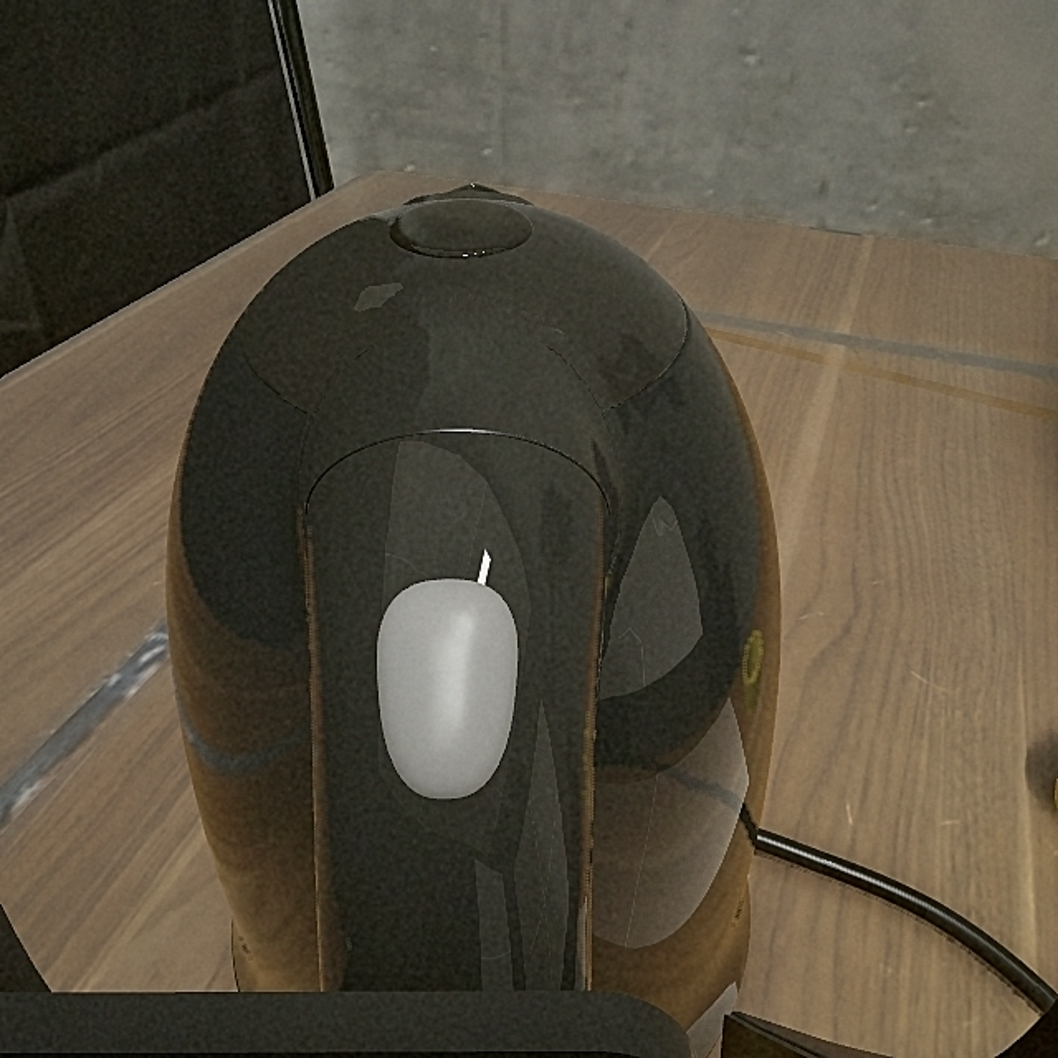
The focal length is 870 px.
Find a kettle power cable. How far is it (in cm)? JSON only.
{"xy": [1022, 977], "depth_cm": 27.3}
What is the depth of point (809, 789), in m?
0.335
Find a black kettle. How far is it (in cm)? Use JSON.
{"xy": [581, 607], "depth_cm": 11.3}
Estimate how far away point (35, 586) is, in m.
0.423
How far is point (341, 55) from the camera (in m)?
0.890
